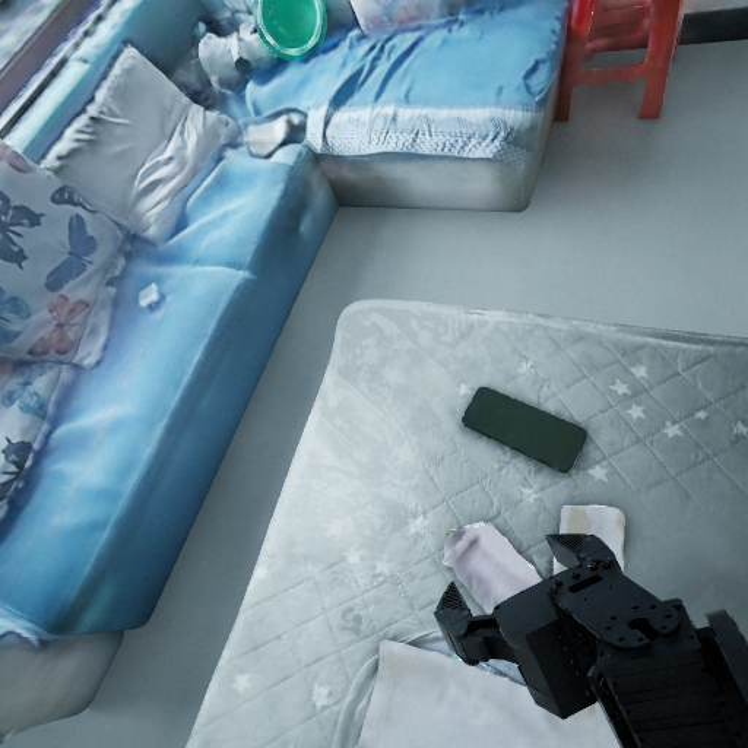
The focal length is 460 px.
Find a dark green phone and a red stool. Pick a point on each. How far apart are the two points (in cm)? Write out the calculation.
Dark green phone: pixel (522, 418), depth: about 63.0 cm
Red stool: pixel (653, 73), depth: about 145.9 cm
Offset across the image: about 123.2 cm
Depth offset = 145.9 - 63.0 = 82.9 cm
Total distance = sqrt(offset across the image^2 + depth offset^2) = sqrt(123.2^2 + 82.9^2) = 148.5 cm
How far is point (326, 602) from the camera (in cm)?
61.3
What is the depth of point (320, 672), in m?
0.58
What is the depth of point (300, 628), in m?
0.61
